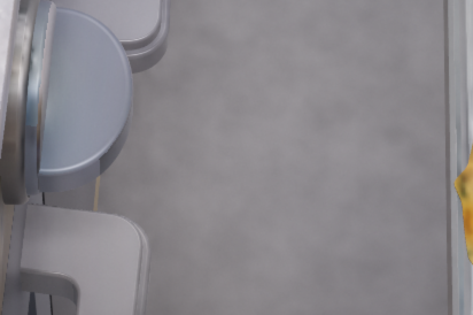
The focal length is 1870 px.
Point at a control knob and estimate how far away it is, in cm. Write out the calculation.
Pixel: (91, 70)
Endpoints: (75, 188), (85, 12)
Apparent size = √((85 − 75)² + (188 − 12)²) = 176 px
True size ≈ 4.6 cm
Depth = focal length × true size / apparent size = 1870 × 4.6 / 176 = 48.9 cm
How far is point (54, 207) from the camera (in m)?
0.55
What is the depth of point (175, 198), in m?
1.08
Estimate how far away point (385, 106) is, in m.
1.12
